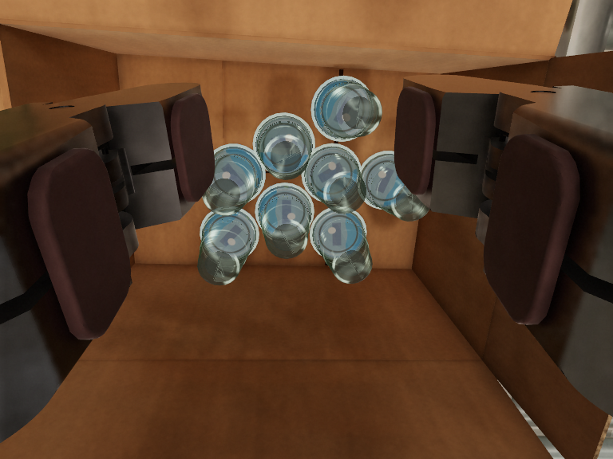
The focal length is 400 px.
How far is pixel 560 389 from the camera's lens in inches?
8.93

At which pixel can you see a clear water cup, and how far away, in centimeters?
[239,235], 38.0 centimeters

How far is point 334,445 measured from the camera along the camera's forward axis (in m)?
0.228

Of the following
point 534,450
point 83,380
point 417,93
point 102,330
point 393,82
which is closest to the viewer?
point 102,330

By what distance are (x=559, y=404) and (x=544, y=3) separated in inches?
8.81

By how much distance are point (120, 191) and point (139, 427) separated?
0.190 meters

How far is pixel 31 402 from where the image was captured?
5.7 centimetres

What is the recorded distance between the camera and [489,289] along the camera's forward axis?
297mm

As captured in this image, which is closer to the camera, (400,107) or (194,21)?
(400,107)

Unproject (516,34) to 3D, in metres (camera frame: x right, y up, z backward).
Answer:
(0.119, 0.111, -0.229)

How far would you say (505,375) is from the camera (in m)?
0.276

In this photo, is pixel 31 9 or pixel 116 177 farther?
pixel 31 9

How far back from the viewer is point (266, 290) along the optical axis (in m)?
0.394

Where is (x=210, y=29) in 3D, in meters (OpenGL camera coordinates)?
(-0.052, 0.109, -0.219)

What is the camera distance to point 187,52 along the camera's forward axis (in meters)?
0.318

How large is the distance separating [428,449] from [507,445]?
1.88 inches

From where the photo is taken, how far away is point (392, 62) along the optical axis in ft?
1.014

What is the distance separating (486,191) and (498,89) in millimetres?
28
